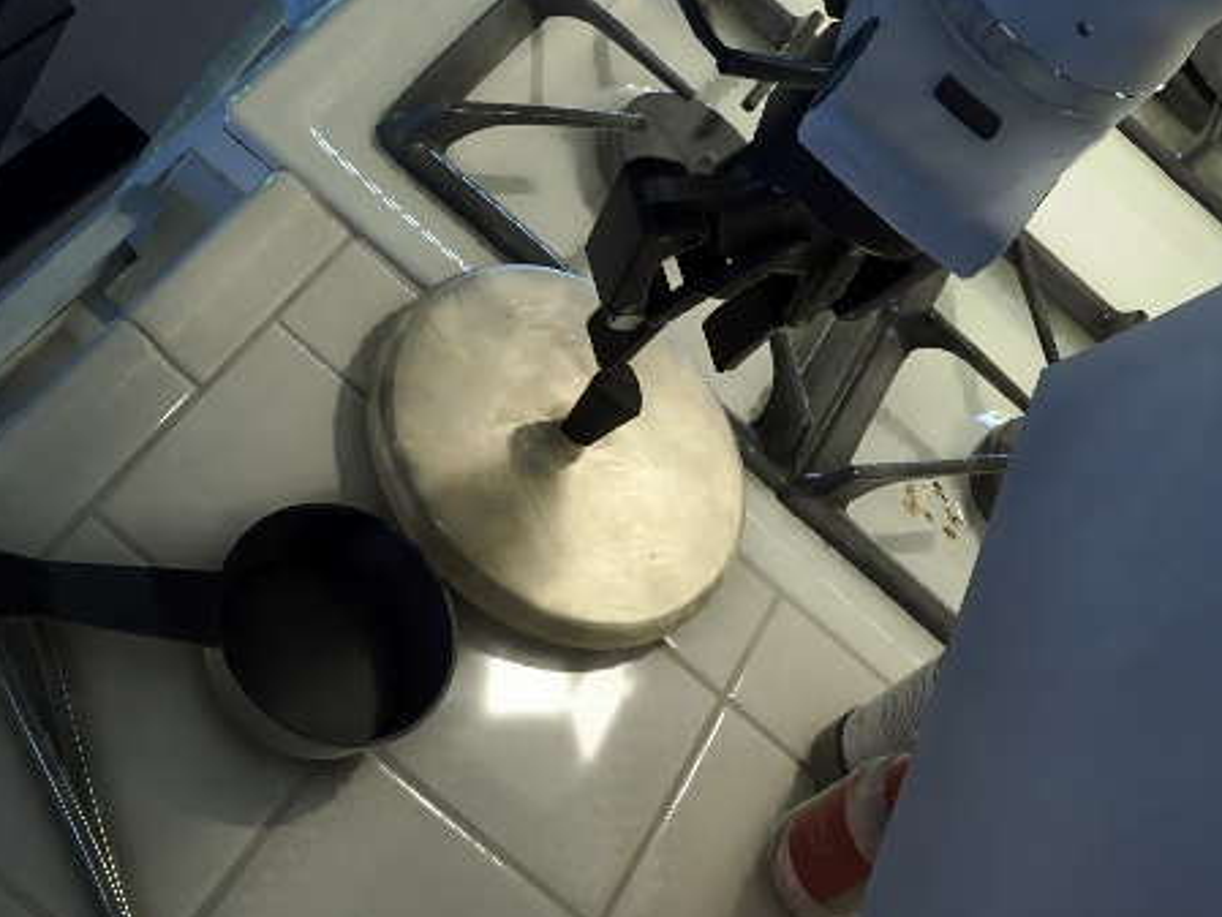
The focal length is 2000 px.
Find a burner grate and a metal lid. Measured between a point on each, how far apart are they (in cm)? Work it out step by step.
Burner grate: at (406, 131), depth ~ 83.2 cm
Metal lid: at (532, 540), depth ~ 72.9 cm
Offset in the image plane ~ 16.2 cm
Depth offset = 83.2 - 72.9 = 10.3 cm
Straight-line distance = sqrt(offset in the image plane**2 + depth offset**2) = sqrt(16.2**2 + 10.3**2) = 19.2 cm
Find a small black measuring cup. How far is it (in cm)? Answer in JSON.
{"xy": [327, 616], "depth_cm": 68.7}
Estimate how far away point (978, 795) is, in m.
0.452
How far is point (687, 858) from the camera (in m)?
0.712
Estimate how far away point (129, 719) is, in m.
0.633
